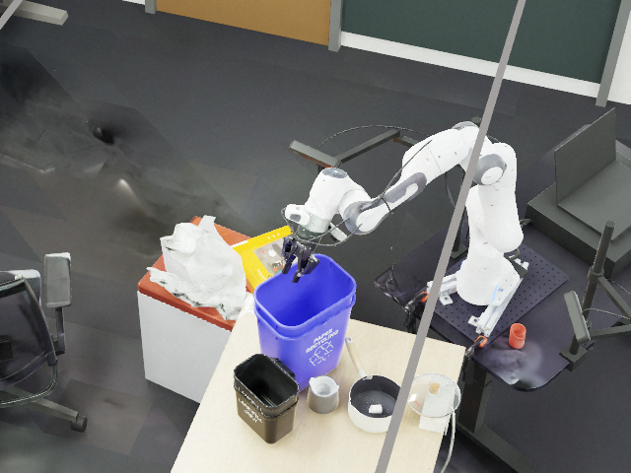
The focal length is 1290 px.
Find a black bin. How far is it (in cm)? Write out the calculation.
Pixel: (253, 373)
Endpoints: (244, 359), (290, 405)
Apparent span = √((290 − 244)² + (405 − 359)²) = 65 px
True span ≈ 19.6 cm
Depth = focal length × true span / apparent span = 1290 × 19.6 / 65 = 389.0 cm
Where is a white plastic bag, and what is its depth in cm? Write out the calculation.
Pixel: (198, 284)
Endpoints: (184, 300), (223, 240)
Apparent span = √((223 − 184)² + (300 − 240)²) = 72 px
True span ≈ 24.3 cm
Depth = focal length × true span / apparent span = 1290 × 24.3 / 72 = 435.4 cm
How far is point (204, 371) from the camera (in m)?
4.68
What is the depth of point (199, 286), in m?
4.36
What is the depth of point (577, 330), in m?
3.58
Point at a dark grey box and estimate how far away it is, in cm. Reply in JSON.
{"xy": [563, 226], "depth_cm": 444.0}
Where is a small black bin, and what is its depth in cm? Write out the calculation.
Pixel: (273, 431)
Endpoints: (236, 408), (294, 423)
Apparent span = √((294 − 236)² + (423 − 408)²) = 60 px
True span ≈ 18.1 cm
Depth = focal length × true span / apparent span = 1290 × 18.1 / 60 = 389.2 cm
